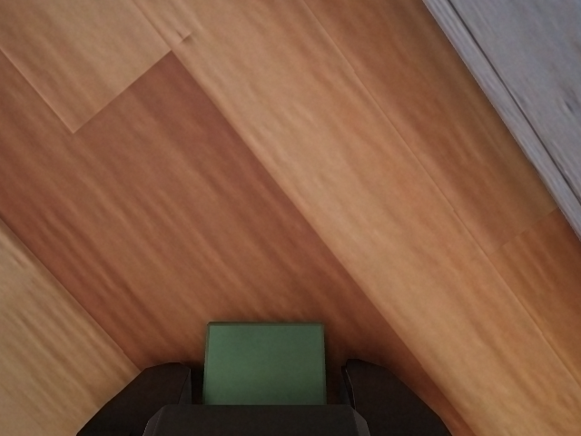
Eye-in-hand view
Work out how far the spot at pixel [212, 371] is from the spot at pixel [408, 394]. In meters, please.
0.045
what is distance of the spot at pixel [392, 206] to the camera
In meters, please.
0.131
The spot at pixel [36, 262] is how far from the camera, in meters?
0.132
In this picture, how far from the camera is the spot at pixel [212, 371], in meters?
0.129
